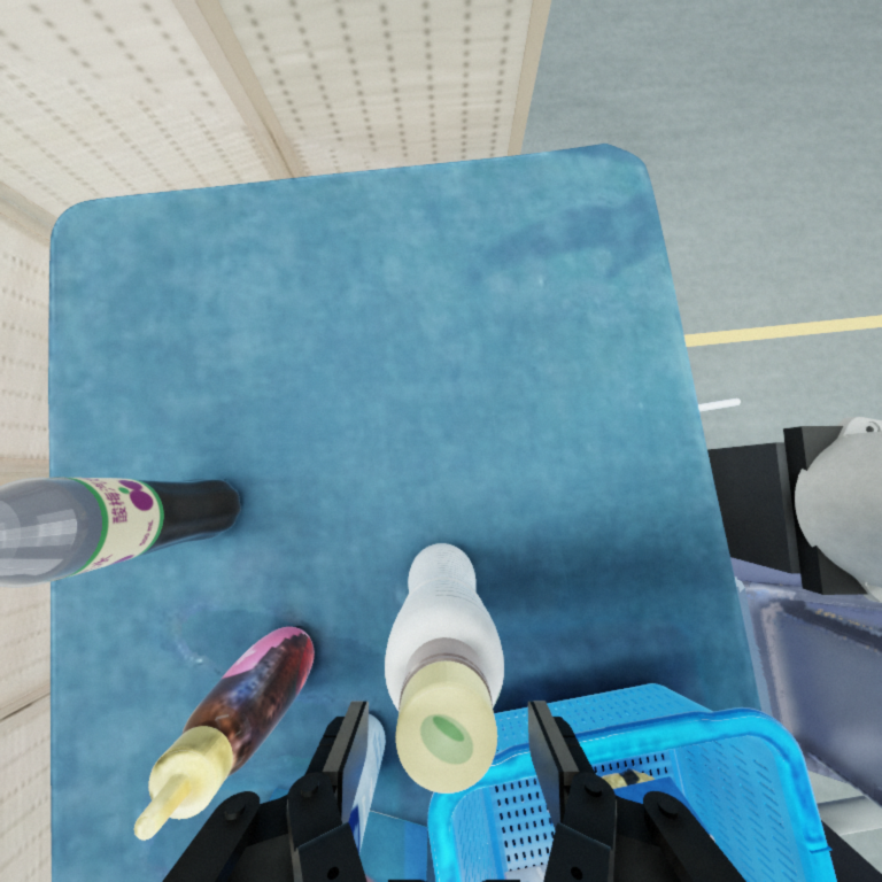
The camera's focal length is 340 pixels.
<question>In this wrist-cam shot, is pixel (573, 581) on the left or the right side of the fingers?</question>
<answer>right</answer>
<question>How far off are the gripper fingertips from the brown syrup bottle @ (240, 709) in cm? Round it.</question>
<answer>18 cm</answer>
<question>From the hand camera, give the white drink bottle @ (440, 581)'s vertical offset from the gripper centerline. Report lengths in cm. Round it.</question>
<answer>3 cm up</answer>
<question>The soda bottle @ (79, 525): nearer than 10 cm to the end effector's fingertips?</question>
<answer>no</answer>
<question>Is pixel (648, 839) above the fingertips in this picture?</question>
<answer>no</answer>
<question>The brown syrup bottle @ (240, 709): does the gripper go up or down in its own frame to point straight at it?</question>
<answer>down</answer>
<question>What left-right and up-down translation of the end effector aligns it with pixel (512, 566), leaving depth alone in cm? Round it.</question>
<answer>7 cm right, 1 cm up</answer>
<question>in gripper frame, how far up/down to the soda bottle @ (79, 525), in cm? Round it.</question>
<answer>8 cm up</answer>
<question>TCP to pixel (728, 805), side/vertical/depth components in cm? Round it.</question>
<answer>24 cm right, 17 cm down, 16 cm forward</answer>
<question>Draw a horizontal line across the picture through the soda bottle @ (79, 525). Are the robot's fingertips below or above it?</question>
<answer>below</answer>
